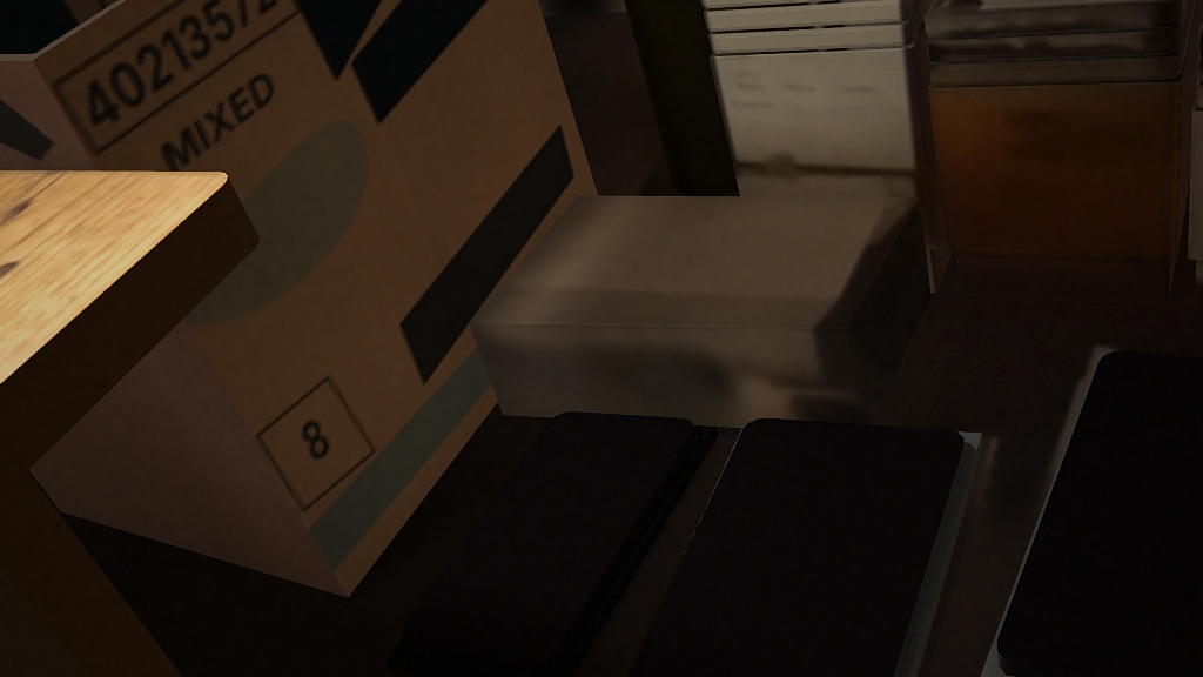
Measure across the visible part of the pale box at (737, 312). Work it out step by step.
Actual size ≈ 20.4 cm
Endpoints: (478, 312), (924, 312)
Apparent size = 924 - 478 = 446 px
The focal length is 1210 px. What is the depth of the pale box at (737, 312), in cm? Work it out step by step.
Depth = focal length · actual size / apparent size = 1210 · 20.4 / 446 = 55.3 cm
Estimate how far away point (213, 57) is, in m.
0.431
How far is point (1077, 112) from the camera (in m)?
0.488
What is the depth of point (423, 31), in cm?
52.7
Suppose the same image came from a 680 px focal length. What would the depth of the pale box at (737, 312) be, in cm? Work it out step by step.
Depth = focal length · actual size / apparent size = 680 · 20.4 / 446 = 31.1 cm
